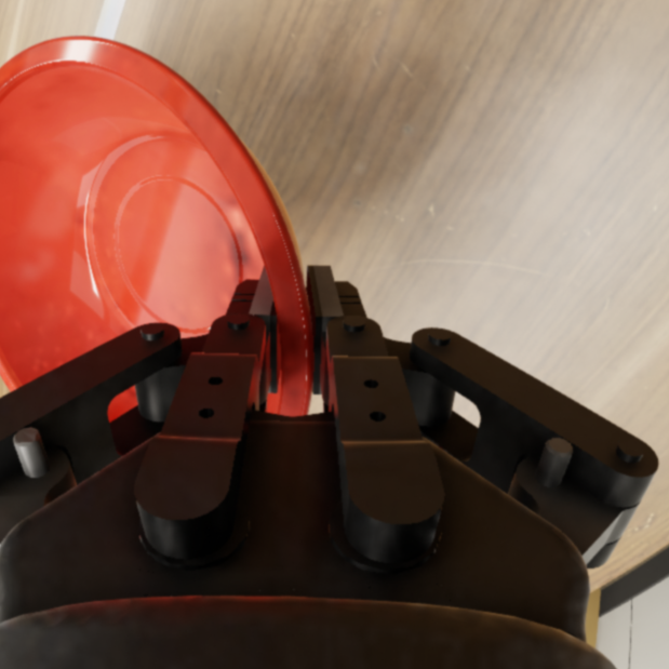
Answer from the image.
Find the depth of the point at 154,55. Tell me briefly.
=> About 26.0 cm from the camera.
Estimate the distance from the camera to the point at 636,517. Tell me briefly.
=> Somewhere near 26.8 cm.
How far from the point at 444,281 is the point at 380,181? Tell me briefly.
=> That's roughly 5.8 cm.
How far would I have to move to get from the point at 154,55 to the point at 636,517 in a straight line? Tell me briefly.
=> The distance is about 39.0 cm.
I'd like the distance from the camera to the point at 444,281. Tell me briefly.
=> Somewhere near 25.6 cm.
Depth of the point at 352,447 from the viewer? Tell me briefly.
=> 7.0 cm from the camera.
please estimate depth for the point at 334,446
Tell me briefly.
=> It's 8.2 cm away.
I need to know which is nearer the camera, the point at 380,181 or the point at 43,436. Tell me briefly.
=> Closer: the point at 43,436
